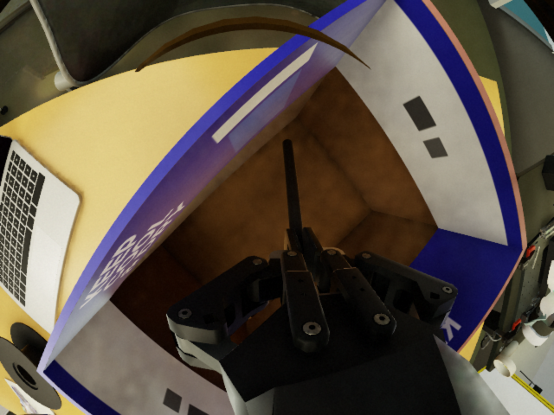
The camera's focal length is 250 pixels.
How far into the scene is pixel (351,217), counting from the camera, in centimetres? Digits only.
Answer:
30.5
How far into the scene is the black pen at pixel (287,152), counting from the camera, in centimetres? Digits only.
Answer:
21.3
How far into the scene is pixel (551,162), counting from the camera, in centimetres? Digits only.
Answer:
30.5
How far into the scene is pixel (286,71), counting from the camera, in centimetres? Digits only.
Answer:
6.8
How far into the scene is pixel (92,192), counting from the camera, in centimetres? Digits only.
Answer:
26.2
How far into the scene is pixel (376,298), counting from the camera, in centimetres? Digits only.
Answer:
8.4
